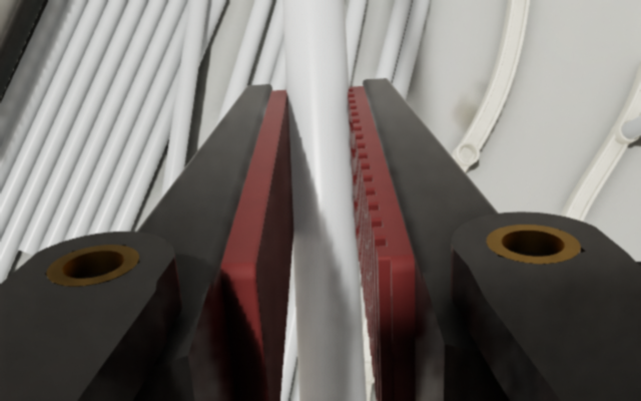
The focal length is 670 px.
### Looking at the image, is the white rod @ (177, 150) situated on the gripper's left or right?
Left

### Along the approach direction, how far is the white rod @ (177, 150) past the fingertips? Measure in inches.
10.5 inches

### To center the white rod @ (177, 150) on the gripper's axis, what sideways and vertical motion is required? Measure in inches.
Left 3.3 inches, then down 3.3 inches

